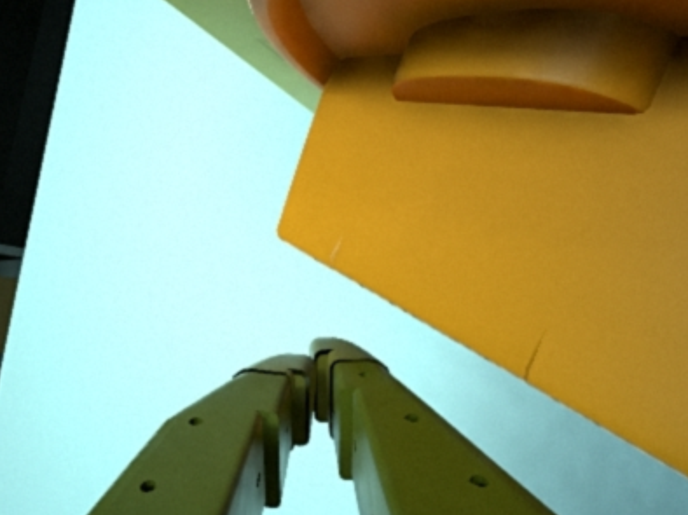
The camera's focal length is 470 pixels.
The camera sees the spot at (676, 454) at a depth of 4.6 cm.
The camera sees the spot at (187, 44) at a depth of 38.5 cm.
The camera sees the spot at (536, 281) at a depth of 5.6 cm.
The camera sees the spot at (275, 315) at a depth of 29.6 cm.
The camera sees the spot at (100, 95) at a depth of 44.2 cm.
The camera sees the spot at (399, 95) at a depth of 7.3 cm.
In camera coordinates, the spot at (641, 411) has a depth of 4.8 cm.
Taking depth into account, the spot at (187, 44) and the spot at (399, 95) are 38.3 cm apart.
